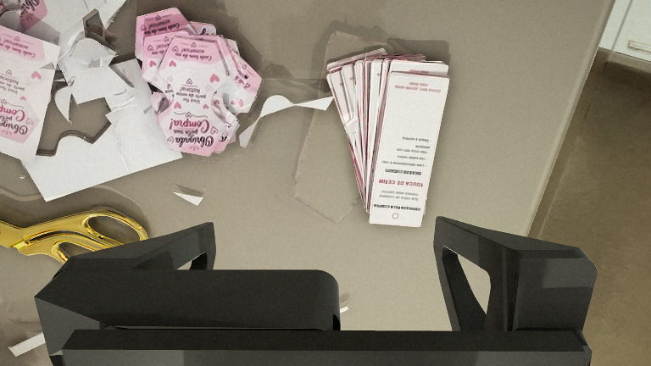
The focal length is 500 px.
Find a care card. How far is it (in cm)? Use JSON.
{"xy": [420, 101], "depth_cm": 36.3}
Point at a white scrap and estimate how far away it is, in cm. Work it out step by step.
Location: (73, 168)
Edge pixels: (66, 136), (84, 188)
Size in the image = √((84 − 66)² + (188 − 136)²) = 55 px
Actual size ≈ 4.4 cm
Distance from the camera = focal length × actual size / size in the image = 500 × 4.4 / 55 = 40.0 cm
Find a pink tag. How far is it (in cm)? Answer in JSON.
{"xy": [153, 47], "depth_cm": 34.4}
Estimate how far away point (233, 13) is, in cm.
34.8
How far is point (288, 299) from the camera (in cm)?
11.3
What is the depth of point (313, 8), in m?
0.347
